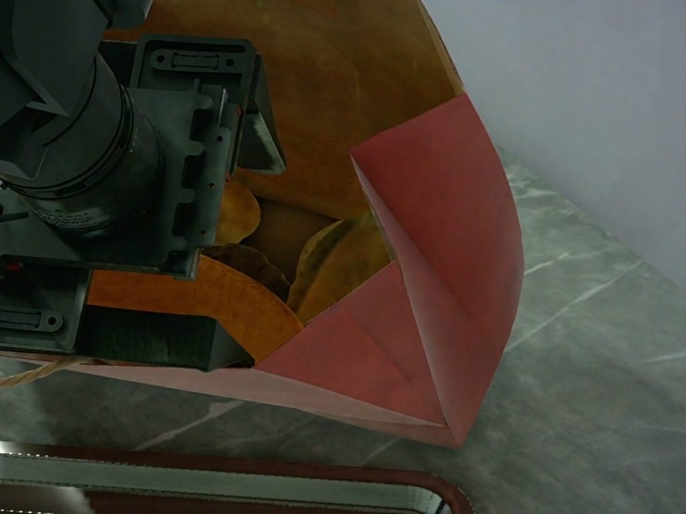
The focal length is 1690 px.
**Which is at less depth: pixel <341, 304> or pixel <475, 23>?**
Pixel <341, 304>.

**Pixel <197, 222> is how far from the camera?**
About 65.9 centimetres.

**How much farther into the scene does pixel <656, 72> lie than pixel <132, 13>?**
About 39.9 centimetres.

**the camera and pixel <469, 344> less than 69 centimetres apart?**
No.

